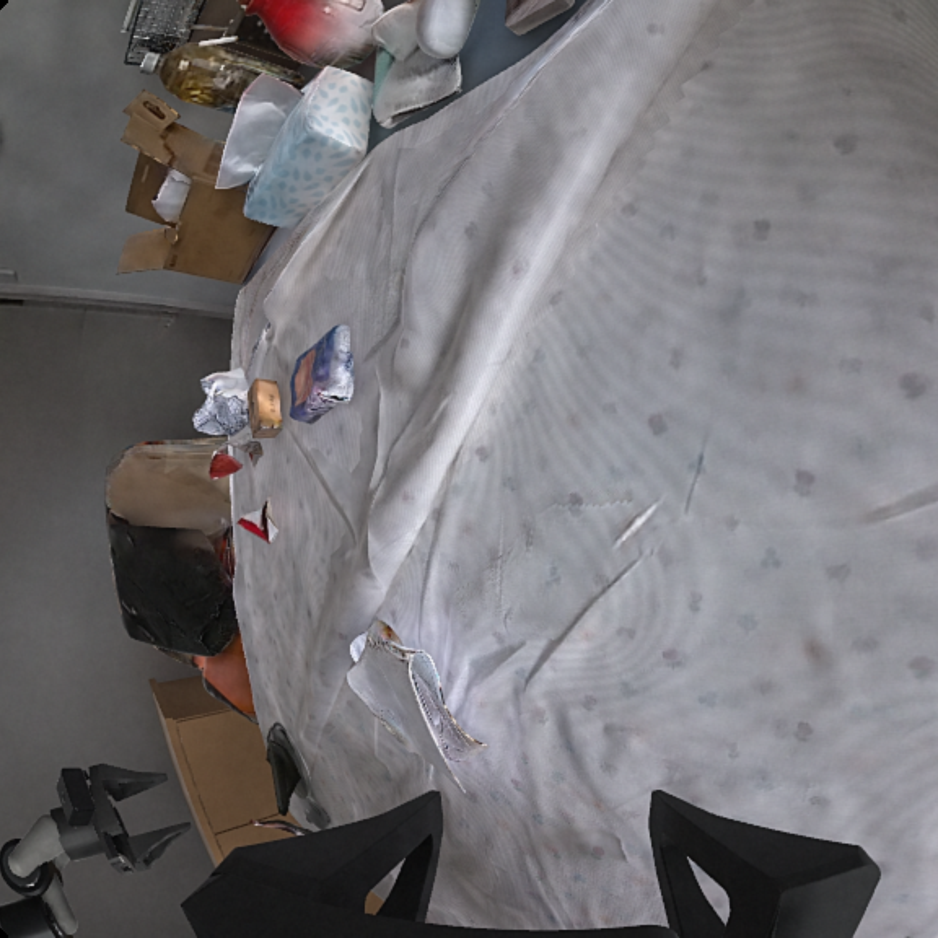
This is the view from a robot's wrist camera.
| end effector advance needed to reach pixel (578, 191) | 51 mm |
| end effector advance needed to reach pixel (440, 390) | 104 mm |
| end effector advance needed to reach the folded grey sheet at (394, 688) | 114 mm |
